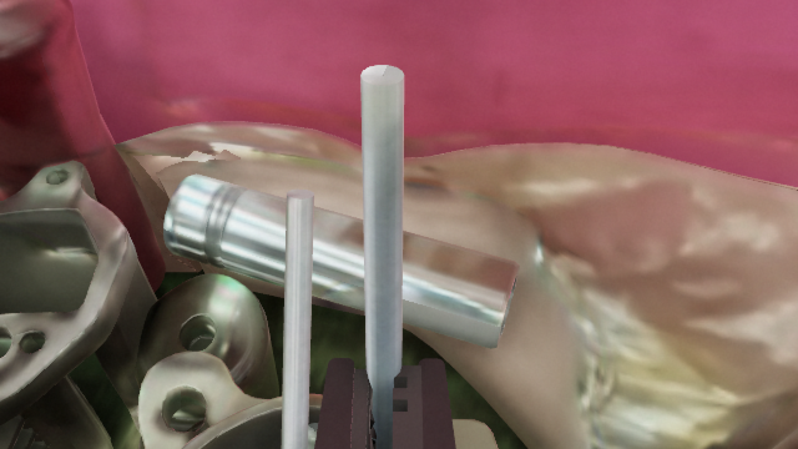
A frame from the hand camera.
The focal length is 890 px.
<question>What's the spacing between the jaw tips and the long chrome socket at x=216, y=236?
[a] 6.1 centimetres [b] 11.9 centimetres [c] 3.2 centimetres [d] 1.6 centimetres</question>
<answer>[b]</answer>
